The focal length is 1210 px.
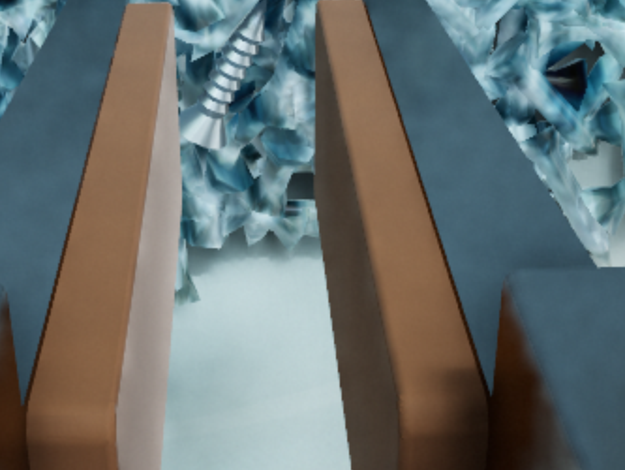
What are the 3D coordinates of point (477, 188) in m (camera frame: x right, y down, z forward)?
(0.007, -0.002, 0.054)

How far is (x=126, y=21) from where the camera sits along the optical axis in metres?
0.076

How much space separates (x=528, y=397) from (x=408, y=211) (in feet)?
0.063

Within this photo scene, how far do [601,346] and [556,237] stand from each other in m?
0.016

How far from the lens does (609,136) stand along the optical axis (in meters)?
0.107

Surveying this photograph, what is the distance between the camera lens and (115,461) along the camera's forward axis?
41mm

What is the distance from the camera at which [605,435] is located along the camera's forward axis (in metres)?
0.031

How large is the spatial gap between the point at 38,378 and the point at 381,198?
0.019m

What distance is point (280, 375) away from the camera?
0.117 meters

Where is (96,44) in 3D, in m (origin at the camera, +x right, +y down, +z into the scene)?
(-0.013, -0.011, 0.071)

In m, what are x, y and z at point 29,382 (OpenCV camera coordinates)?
(-0.010, 0.005, 0.041)

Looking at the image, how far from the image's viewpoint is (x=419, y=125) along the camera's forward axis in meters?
0.061

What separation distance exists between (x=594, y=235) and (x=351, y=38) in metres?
0.043

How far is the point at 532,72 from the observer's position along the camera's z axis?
106 millimetres

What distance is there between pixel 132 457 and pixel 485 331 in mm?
14

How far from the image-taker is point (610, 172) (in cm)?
10.9

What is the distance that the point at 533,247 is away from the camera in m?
0.050
